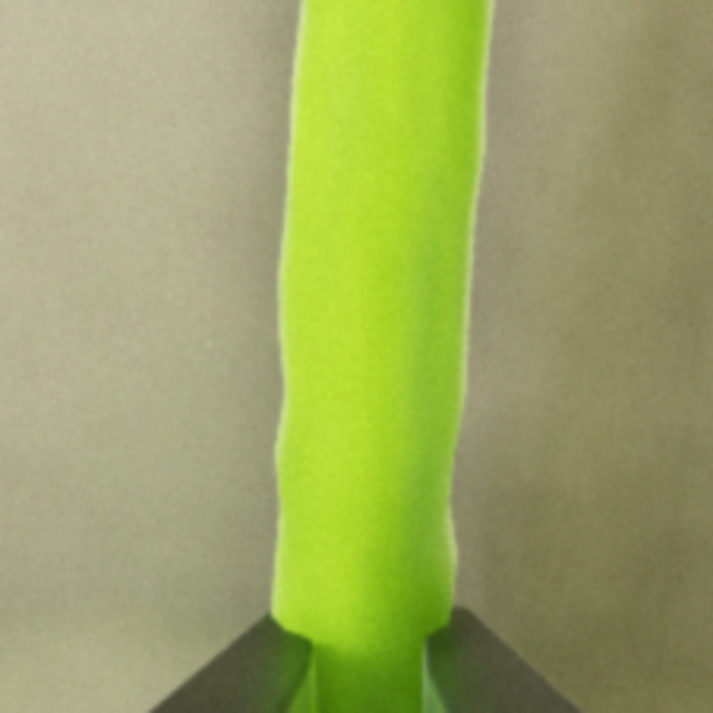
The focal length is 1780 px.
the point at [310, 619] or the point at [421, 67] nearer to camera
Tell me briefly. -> The closer one is the point at [421, 67].
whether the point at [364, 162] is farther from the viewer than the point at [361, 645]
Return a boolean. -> false
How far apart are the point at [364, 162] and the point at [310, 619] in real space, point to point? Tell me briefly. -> I'd say 1.6 in.
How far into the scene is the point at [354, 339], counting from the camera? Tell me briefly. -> I'd say 5.0 in.
